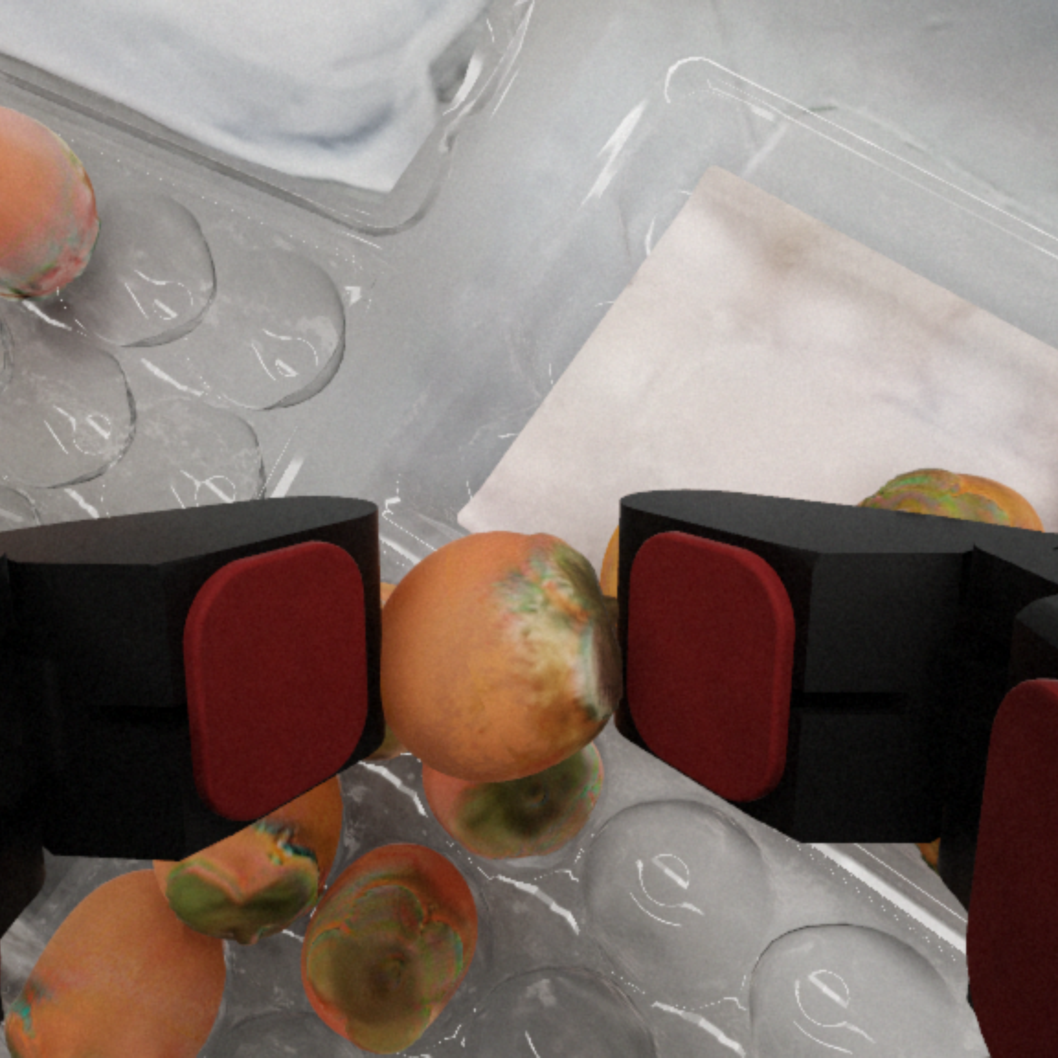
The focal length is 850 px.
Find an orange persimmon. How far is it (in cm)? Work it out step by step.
Location: (476, 625)
Edge pixels: (501, 531), (501, 782)
Apparent span = 782 − 531 = 251 px
True span ≈ 3.9 cm
Distance = focal length × true span ÷ apparent span = 850 × 3.9 ÷ 251 = 13.2 cm
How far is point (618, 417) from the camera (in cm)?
23.6
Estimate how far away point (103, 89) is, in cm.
24.1
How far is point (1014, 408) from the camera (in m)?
0.225
